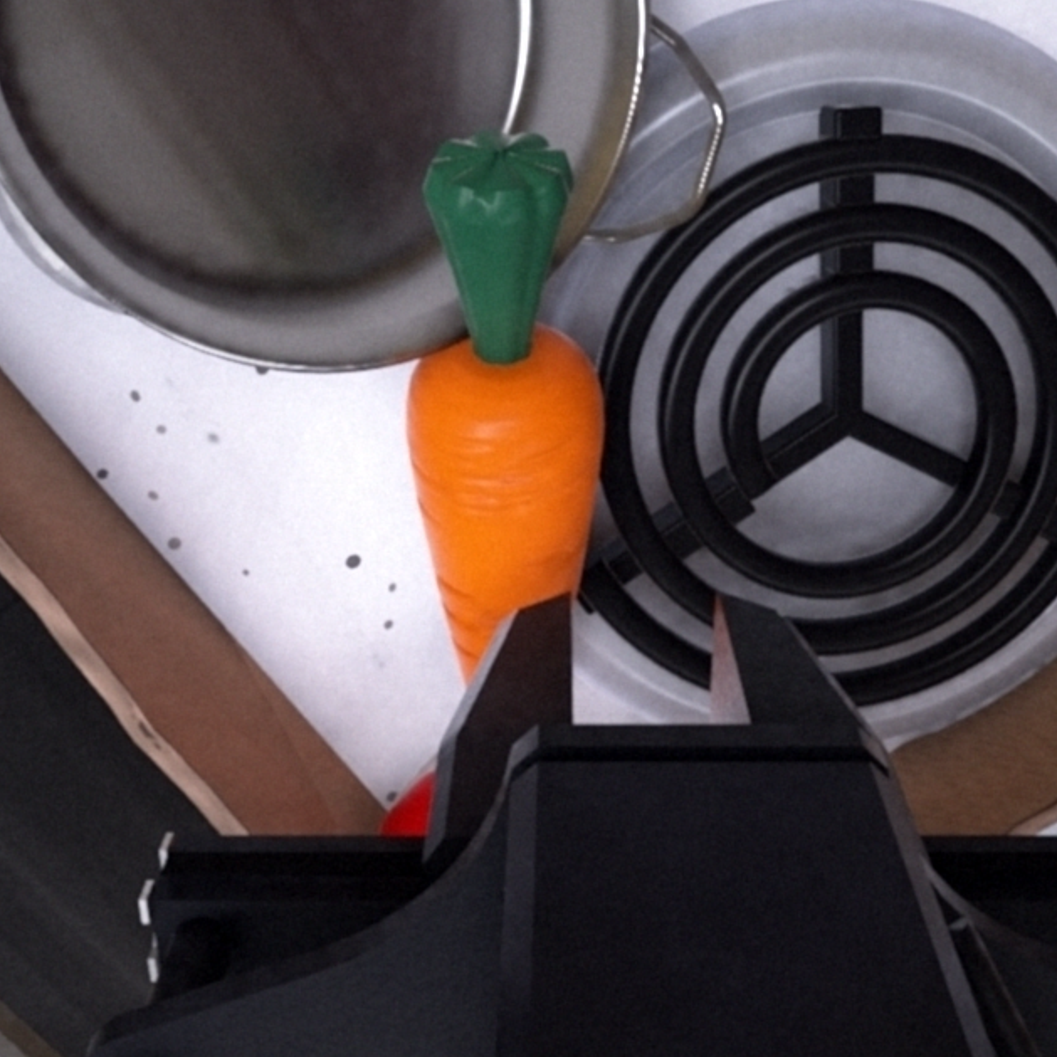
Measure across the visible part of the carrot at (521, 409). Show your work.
Physical span ≈ 2.8 cm
Opposite edges: (405, 409), (603, 409)
Span in the image = 603 - 405 = 198 px
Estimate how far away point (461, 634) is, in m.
0.222
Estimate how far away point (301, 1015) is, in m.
0.113
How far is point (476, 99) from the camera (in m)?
0.216
